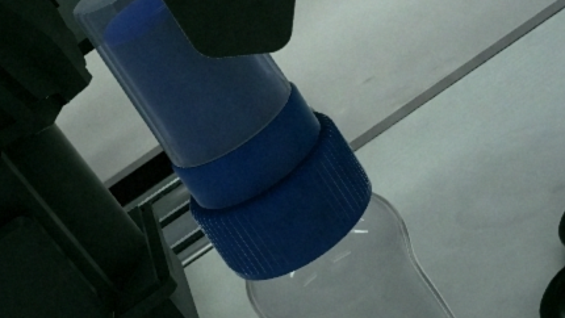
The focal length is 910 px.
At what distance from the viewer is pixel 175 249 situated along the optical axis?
1.155 ft

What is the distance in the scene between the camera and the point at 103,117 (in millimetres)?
545

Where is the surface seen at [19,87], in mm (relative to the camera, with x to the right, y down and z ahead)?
(-66, -18, 230)

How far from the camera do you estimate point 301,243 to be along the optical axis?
14.0 centimetres

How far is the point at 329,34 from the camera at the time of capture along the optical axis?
44.1cm

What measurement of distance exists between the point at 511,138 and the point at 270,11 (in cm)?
18.9

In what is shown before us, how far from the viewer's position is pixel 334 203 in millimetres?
141

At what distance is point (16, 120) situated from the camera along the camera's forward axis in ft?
0.776

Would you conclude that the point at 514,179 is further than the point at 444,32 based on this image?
No

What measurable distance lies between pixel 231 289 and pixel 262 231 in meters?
0.160

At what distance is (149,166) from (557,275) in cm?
40.2

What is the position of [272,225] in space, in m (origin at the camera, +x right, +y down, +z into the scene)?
(-0.001, 0.010, 0.138)

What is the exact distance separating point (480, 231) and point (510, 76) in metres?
0.083

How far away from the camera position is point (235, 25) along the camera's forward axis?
0.103 m

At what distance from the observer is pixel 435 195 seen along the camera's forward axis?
27.4 cm

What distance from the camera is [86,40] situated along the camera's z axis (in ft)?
3.803

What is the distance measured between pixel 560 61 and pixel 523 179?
0.063m

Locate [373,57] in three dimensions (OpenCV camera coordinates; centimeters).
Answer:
(3.9, -4.3, 38.5)

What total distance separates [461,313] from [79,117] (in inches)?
15.66
